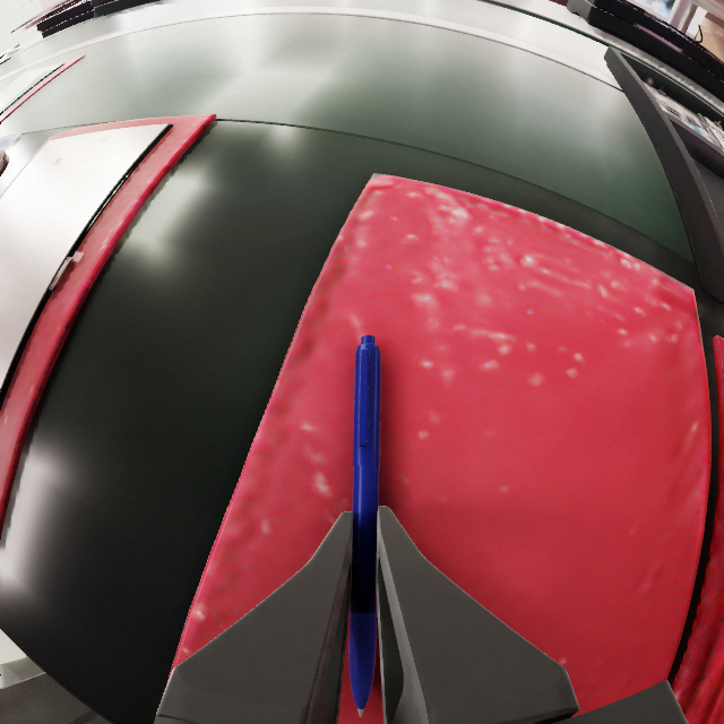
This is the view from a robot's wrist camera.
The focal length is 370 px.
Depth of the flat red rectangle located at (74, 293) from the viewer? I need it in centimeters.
15
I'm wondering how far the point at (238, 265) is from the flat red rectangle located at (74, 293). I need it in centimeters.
9
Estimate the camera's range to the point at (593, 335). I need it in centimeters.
14
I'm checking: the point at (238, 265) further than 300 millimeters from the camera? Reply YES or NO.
NO.
